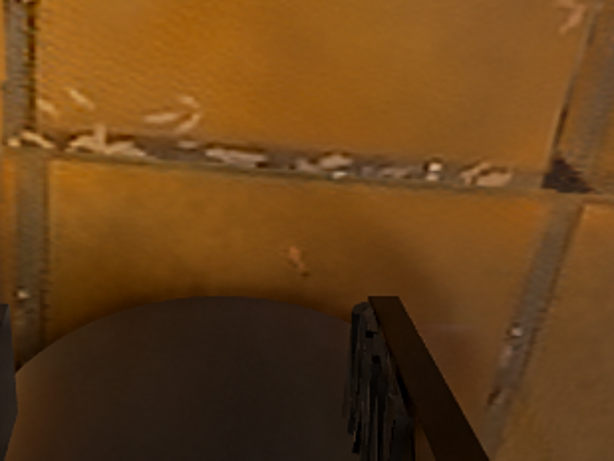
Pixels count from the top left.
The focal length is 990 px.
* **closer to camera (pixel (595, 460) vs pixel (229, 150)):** Pixel (229, 150).
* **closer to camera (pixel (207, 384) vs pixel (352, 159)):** Pixel (207, 384).
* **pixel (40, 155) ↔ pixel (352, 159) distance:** 18.2 cm.
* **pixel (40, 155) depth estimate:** 56.2 cm.
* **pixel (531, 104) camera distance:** 58.7 cm.
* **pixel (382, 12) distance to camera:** 55.1 cm.
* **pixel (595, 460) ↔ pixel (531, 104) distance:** 28.0 cm.
